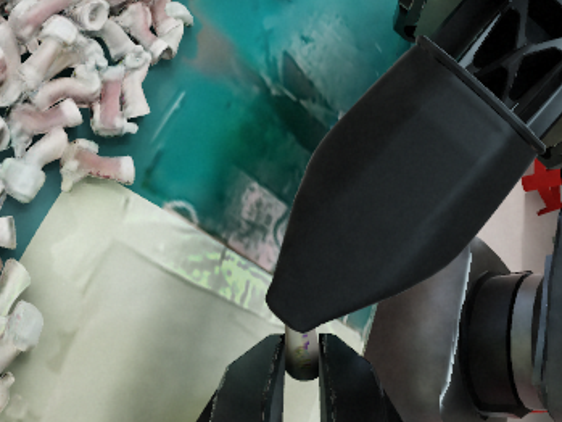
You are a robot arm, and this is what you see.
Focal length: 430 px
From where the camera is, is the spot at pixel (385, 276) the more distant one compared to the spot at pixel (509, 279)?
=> no
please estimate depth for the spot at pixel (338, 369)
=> 0.068 m
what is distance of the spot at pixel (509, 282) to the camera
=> 0.226 m
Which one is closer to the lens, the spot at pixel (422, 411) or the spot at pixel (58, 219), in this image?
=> the spot at pixel (58, 219)
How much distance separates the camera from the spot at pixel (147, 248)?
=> 0.128 m
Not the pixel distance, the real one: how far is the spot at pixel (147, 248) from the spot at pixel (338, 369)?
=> 0.080 m
